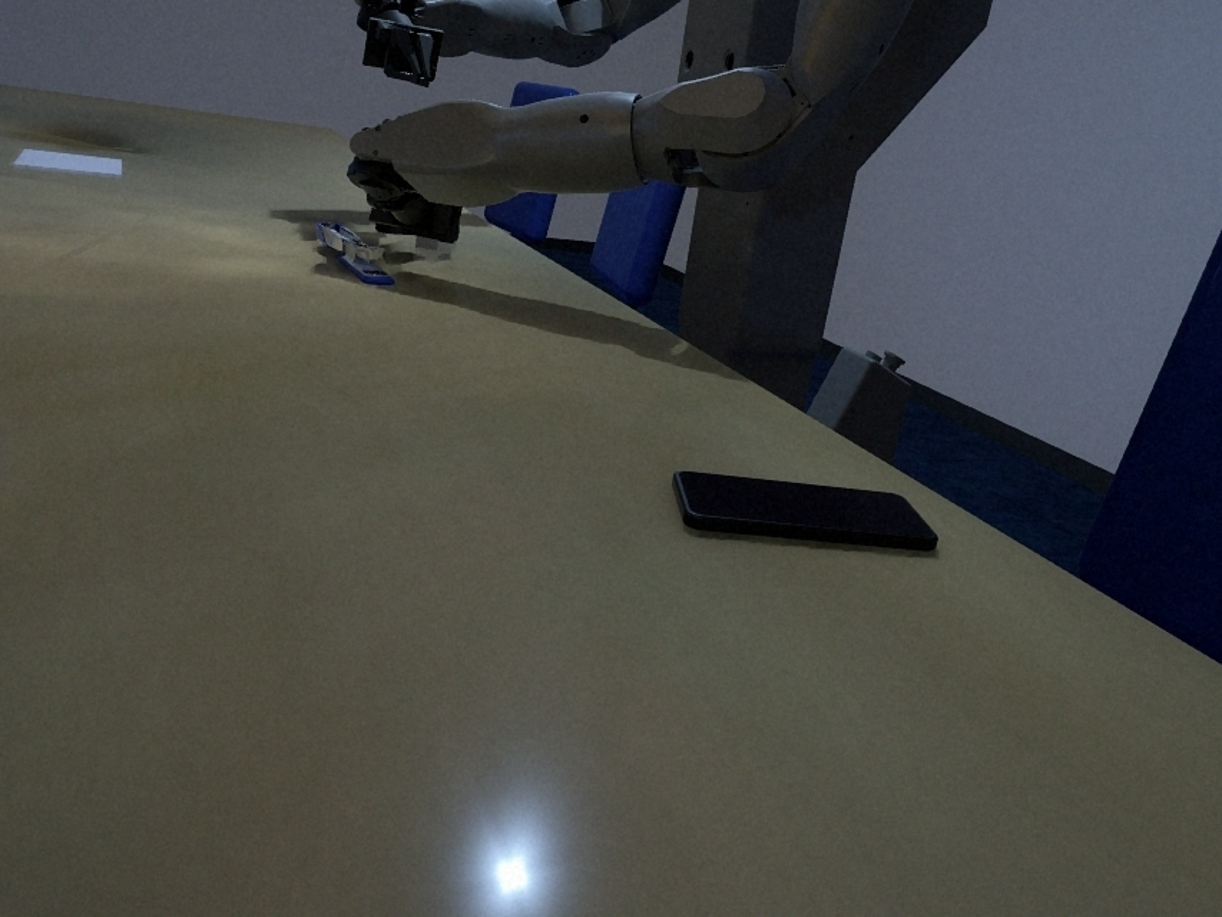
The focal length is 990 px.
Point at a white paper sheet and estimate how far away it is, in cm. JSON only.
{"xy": [75, 161], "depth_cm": 160.5}
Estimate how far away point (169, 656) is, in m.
0.372
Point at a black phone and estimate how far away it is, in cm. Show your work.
Pixel: (721, 505)
Opposite edges: (675, 498), (927, 525)
Span in pixels = √((927 - 675)² + (525 - 498)²) = 253 px
Physical span ≈ 15.6 cm
Distance from the camera = focal length · physical span / span in pixels = 990 · 15.6 / 253 = 61.0 cm
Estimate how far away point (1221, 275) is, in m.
1.034
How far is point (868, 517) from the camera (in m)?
0.600
